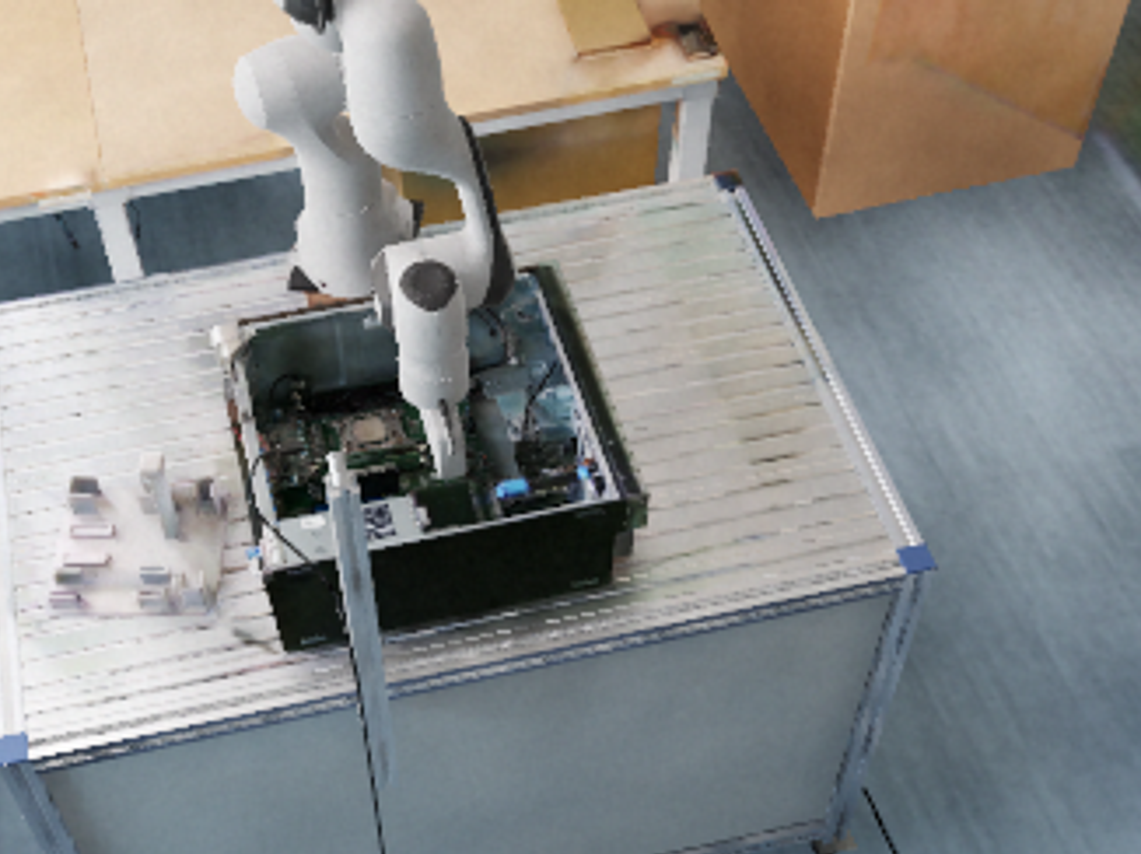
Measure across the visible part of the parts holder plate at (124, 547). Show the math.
Actual size ≈ 21.0 cm
Edges: (130, 615), (149, 452)
Size in the image = √((149 - 130)² + (615 - 452)²) = 164 px
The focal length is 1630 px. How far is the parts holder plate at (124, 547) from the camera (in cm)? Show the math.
Depth = focal length · actual size / size in the image = 1630 · 21.0 / 164 = 208.7 cm
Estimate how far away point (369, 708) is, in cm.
187.0
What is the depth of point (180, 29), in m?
2.859
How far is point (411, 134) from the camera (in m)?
1.833
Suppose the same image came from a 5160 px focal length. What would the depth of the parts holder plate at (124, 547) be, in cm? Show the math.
Depth = focal length · actual size / size in the image = 5160 · 21.0 / 164 = 660.7 cm
